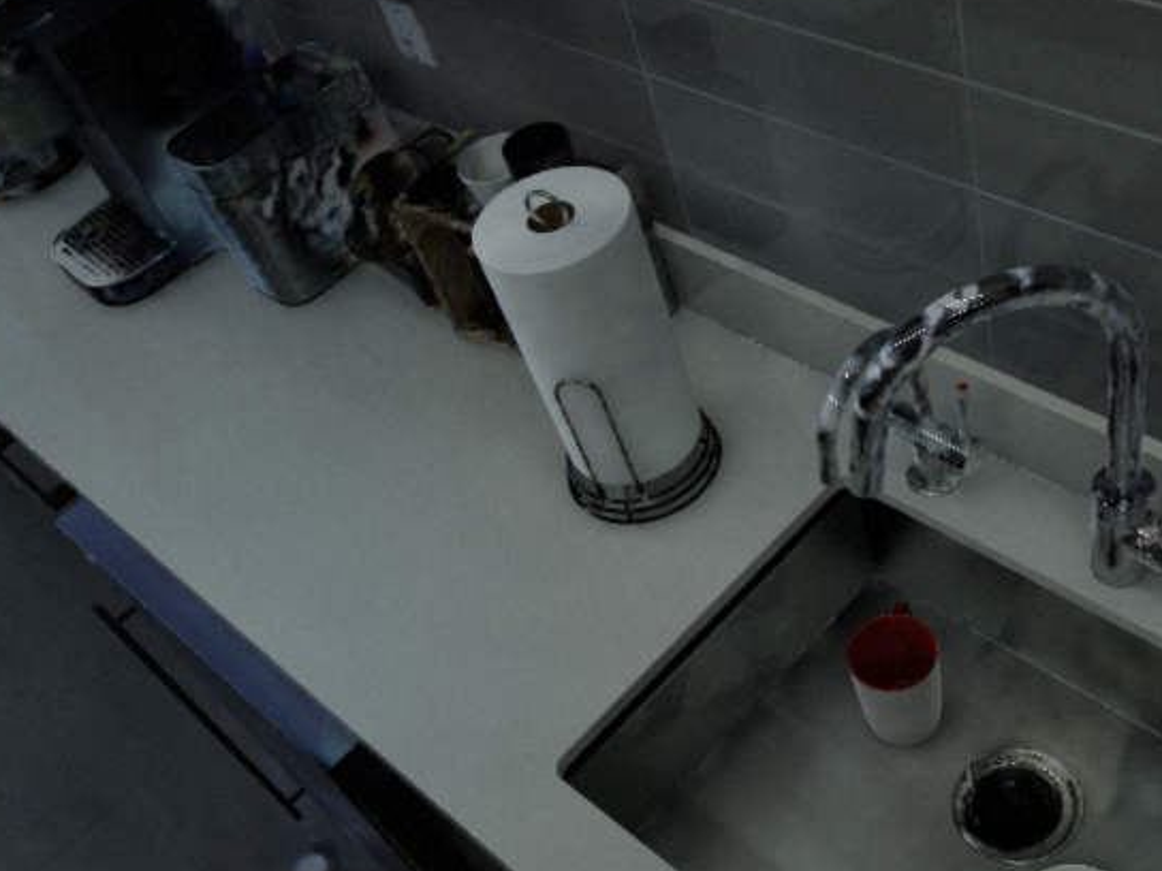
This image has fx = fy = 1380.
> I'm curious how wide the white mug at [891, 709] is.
0.08 m.
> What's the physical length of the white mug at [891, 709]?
0.13 m.
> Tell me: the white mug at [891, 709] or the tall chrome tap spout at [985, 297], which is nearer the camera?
The tall chrome tap spout.
